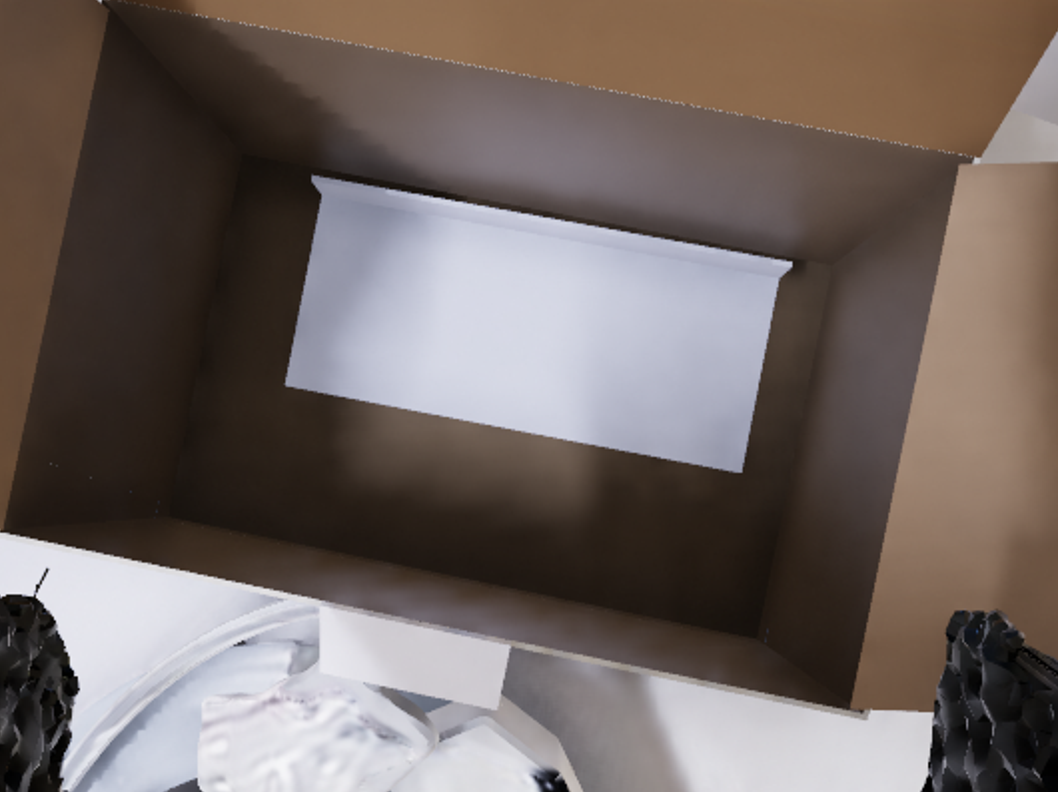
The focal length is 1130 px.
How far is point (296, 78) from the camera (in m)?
0.170
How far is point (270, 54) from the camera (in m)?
0.161
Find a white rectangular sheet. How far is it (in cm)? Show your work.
Location: (482, 282)
Opposite edges: (305, 284), (762, 367)
Size in the image = √((762 - 305)² + (367 - 284)²) = 464 px
Real size ≈ 9.0 cm
Distance = focal length × real size / size in the image = 1130 × 9.0 / 464 = 21.9 cm
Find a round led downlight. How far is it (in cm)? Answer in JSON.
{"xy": [270, 611], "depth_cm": 20.6}
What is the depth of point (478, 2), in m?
0.141
